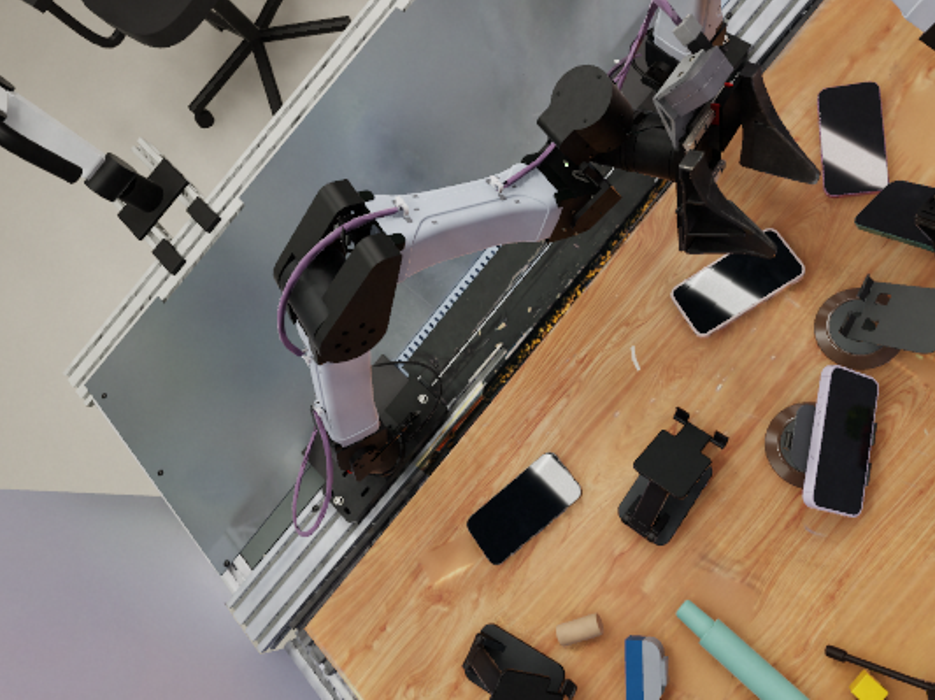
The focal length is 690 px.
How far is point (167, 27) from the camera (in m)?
1.713
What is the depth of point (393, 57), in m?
1.087
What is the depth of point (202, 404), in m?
1.044
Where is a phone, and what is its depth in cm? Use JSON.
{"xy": [539, 483], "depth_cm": 84.6}
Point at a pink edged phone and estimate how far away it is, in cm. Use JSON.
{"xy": [742, 274], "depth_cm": 82.4}
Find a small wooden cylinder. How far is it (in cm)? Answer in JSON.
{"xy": [574, 635], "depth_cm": 77.7}
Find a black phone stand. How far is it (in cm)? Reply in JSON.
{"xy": [658, 493], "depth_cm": 74.7}
